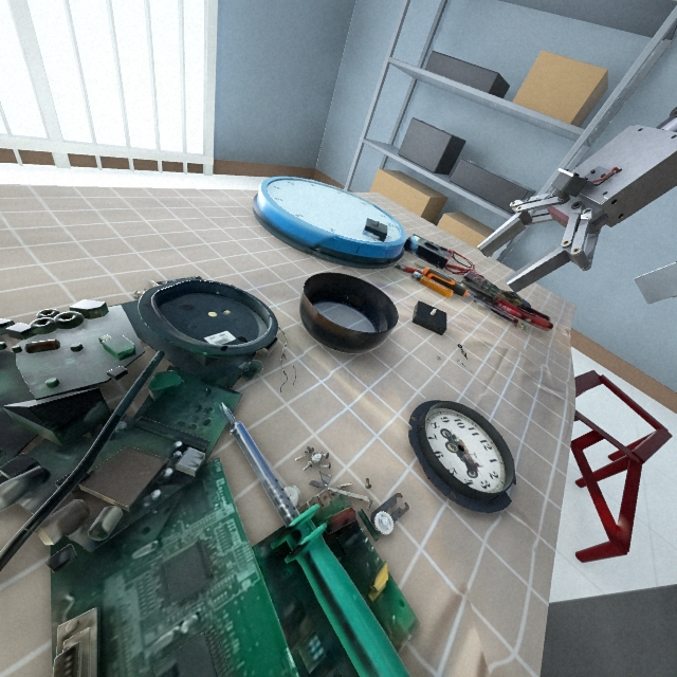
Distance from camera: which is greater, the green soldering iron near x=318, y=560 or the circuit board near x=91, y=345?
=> the circuit board
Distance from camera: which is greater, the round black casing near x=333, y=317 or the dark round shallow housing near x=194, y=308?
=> the round black casing
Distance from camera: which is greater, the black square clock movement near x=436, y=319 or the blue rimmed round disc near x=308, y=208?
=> the blue rimmed round disc
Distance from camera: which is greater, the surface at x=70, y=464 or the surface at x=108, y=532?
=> the surface at x=70, y=464
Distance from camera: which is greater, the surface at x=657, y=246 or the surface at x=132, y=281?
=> the surface at x=657, y=246
